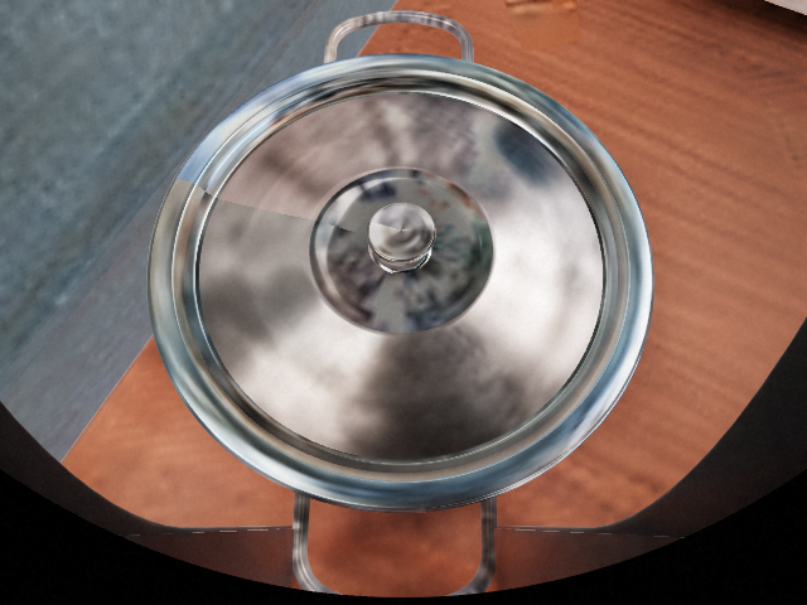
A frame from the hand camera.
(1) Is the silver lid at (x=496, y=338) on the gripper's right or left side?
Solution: right
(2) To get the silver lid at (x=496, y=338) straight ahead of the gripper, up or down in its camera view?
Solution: up
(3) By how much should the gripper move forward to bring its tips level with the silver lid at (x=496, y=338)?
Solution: 0.012 m
